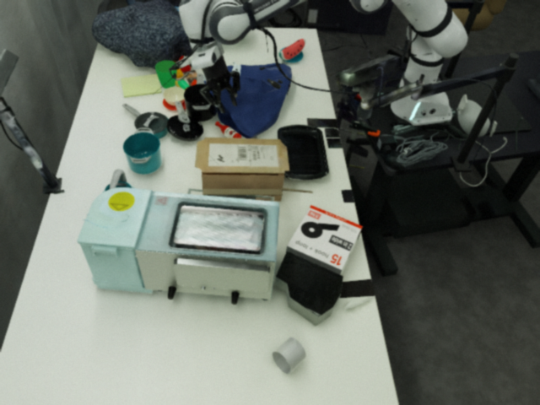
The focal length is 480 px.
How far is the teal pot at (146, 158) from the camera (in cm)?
153.4
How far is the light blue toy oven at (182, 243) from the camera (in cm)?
107.8
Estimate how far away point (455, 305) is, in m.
2.143
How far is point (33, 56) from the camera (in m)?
1.911
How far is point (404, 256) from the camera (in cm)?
229.8
